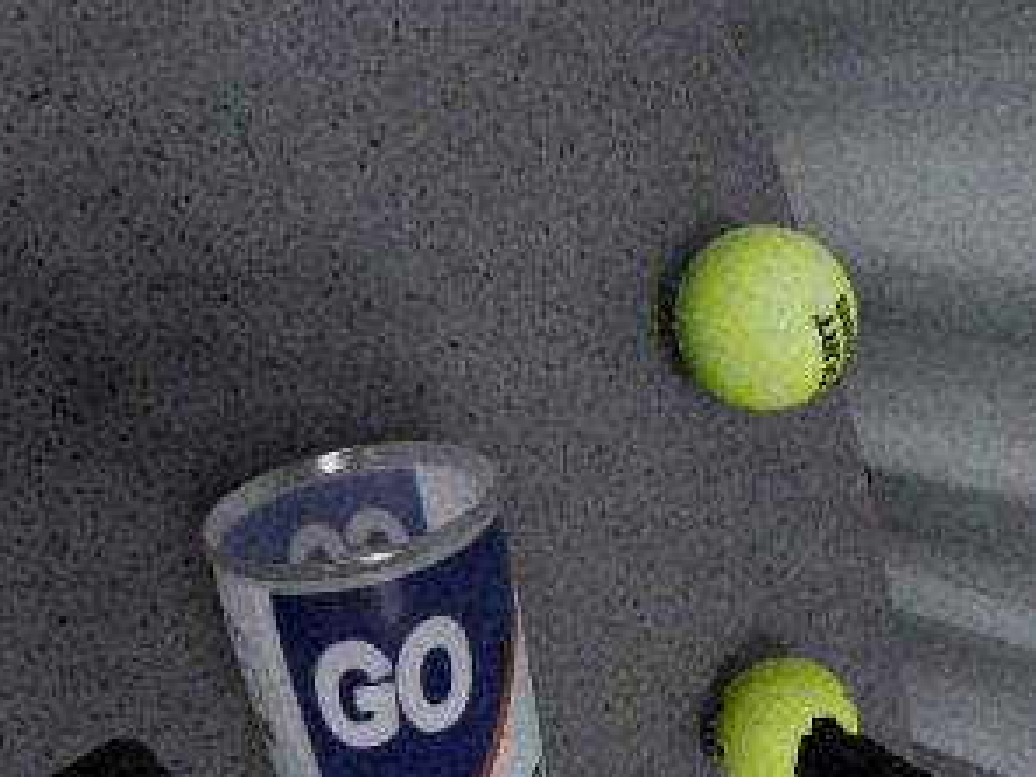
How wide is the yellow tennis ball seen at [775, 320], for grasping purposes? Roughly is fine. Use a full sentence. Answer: The real-world width of the yellow tennis ball seen at [775, 320] is close to 6 centimeters.
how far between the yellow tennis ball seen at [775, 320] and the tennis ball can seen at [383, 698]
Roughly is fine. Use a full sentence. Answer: The estimated distance from the tennis ball can seen at [383, 698] to the yellow tennis ball seen at [775, 320] is 18 centimeters.
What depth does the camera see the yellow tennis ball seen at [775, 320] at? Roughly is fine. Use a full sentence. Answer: The camera sees the yellow tennis ball seen at [775, 320] at a depth of 29 centimeters.
